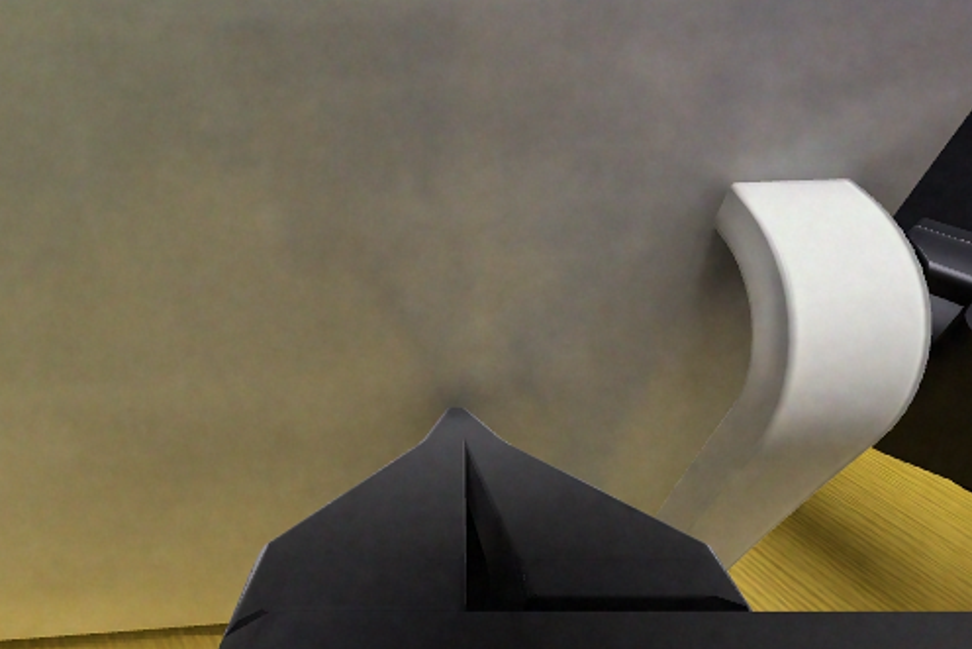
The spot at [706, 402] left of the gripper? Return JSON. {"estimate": false}
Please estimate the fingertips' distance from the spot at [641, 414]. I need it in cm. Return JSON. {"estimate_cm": 5.0}
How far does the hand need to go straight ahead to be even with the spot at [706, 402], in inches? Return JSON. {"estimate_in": 0.3}
